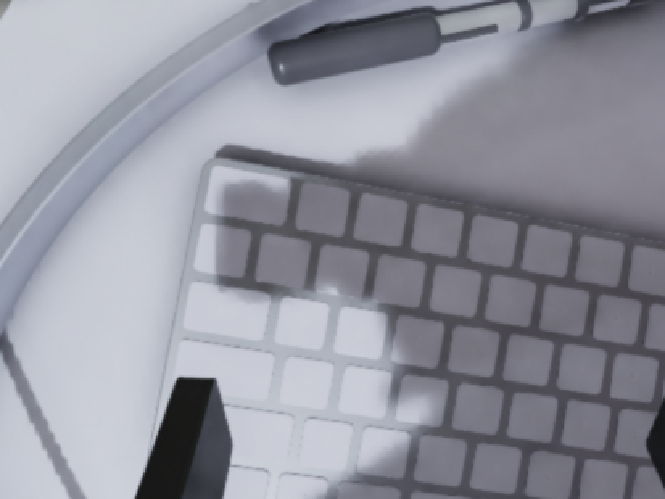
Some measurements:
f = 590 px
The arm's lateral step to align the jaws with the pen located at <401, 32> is five millimetres left.
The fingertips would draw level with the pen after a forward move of one hundred five millimetres.
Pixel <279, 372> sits seventy-six millimetres from the gripper's fingertips.
